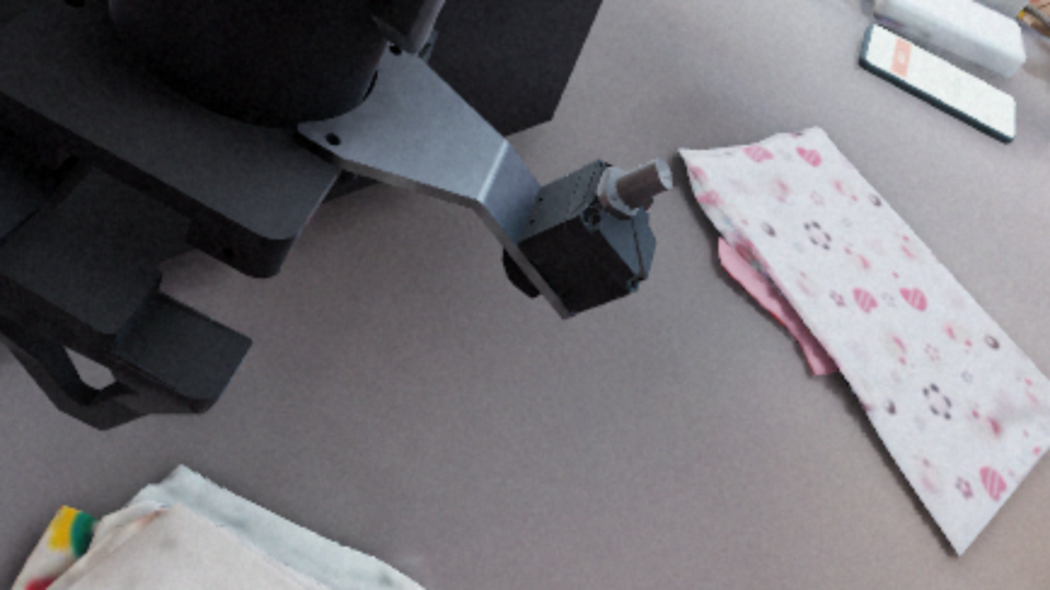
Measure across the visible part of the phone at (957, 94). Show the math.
Actual span ~ 15.8 cm
Endpoints: (861, 42), (1015, 125)
Span in pixels = sqrt((1015 - 861)**2 + (125 - 42)**2) = 175 px
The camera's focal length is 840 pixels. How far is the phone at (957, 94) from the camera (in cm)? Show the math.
Distance = focal length * actual span / span in pixels = 840 * 15.8 / 175 = 75.8 cm
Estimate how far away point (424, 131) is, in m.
0.194
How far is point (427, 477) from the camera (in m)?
0.427
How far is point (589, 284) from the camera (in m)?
0.201
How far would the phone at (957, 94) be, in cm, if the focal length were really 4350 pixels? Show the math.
Distance = focal length * actual span / span in pixels = 4350 * 15.8 / 175 = 392.7 cm
